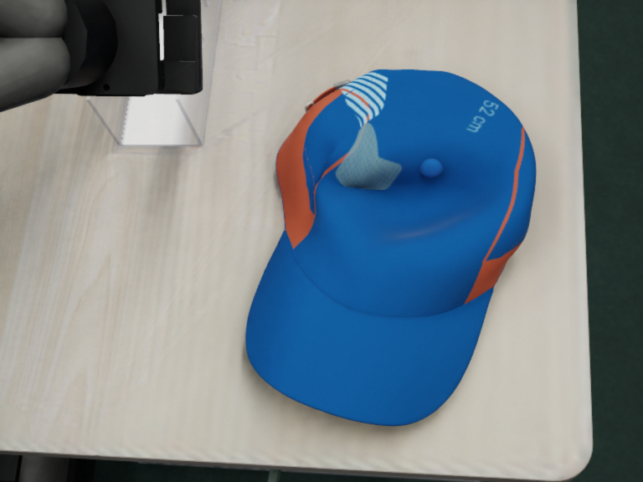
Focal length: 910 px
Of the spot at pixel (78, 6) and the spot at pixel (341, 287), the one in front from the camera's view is the spot at pixel (78, 6).
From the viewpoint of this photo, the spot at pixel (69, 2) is 18.5 inches away.
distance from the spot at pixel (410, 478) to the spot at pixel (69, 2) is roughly 36.8 inches
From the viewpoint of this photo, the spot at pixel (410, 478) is 49.2 inches away.
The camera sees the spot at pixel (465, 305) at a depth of 23.8 inches.
